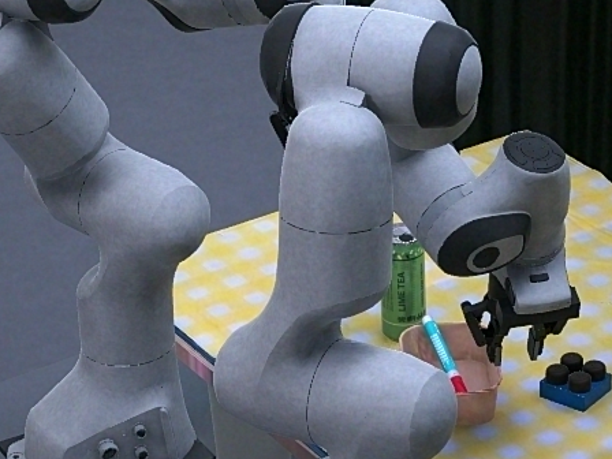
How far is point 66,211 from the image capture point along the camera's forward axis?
10.043ft

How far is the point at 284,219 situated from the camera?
8.496 ft

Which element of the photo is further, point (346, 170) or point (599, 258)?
point (599, 258)

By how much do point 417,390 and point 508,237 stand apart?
0.377 metres

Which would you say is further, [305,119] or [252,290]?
[252,290]

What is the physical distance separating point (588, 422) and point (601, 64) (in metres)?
0.972

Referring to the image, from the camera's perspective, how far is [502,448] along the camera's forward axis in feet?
10.491

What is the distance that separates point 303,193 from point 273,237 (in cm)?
112.2

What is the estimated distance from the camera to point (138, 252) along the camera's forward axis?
9.862ft

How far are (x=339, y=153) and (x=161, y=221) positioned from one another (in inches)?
18.95

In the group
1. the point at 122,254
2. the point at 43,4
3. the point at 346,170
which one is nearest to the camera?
the point at 346,170

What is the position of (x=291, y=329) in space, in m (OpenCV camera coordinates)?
(-0.014, 0.097, 2.621)

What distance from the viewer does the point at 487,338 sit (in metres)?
3.158

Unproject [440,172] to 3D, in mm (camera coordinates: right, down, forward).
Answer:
(147, -62, 2967)

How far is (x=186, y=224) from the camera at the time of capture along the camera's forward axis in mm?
2990

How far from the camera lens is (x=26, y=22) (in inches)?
113.28

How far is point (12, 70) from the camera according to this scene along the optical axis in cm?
285.2
